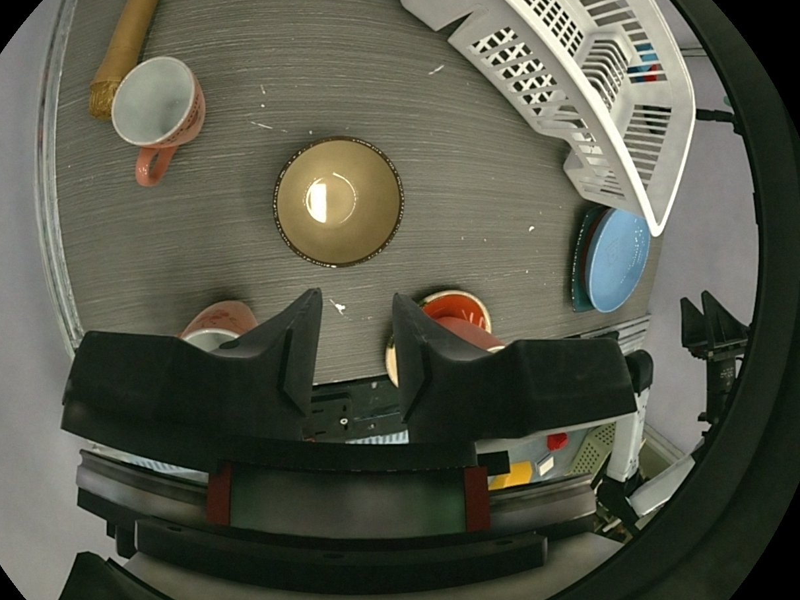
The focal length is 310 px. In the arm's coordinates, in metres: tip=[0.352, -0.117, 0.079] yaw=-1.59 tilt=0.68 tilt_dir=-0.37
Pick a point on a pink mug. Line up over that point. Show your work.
Pink mug: at (156, 100)
Where the gripper would land: (314, 233)
Error right in the picture ~ -0.150 m
Error up in the picture ~ 0.139 m
Picture right, in the arm's axes = (cos(yaw), sin(yaw)) = (cos(-1.59), sin(-1.59)) = (-0.019, -1.000)
Picture up, in the arm's axes = (-sin(yaw), cos(yaw)) = (1.000, -0.019)
Move = error right * picture right + error up * picture up = -0.150 * (-0.019, -1.000) + 0.139 * (1.000, -0.019) = (0.142, 0.147) m
Goal = tip + move = (0.352, -0.117) + (0.142, 0.147) = (0.494, 0.030) m
Distance to move = sqrt(0.142**2 + 0.147**2) = 0.204 m
Lined up before the move (within 0.02 m)? 0.204 >= 0.02, so no
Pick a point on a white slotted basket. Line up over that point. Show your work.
White slotted basket: at (610, 125)
Where the gripper would land: (314, 233)
Error right in the picture ~ 0.237 m
Error up in the picture ~ 0.133 m
Picture right, in the arm's axes = (cos(yaw), sin(yaw)) = (cos(-1.59), sin(-1.59)) = (-0.019, -1.000)
Picture up, in the arm's axes = (-sin(yaw), cos(yaw)) = (1.000, -0.019)
Move = error right * picture right + error up * picture up = 0.237 * (-0.019, -1.000) + 0.133 * (1.000, -0.019) = (0.128, -0.240) m
Goal = tip + move = (0.352, -0.117) + (0.128, -0.240) = (0.480, -0.357) m
Distance to move = sqrt(0.128**2 + (-0.240)**2) = 0.272 m
Lined up before the move (within 0.02 m)? 0.272 >= 0.02, so no
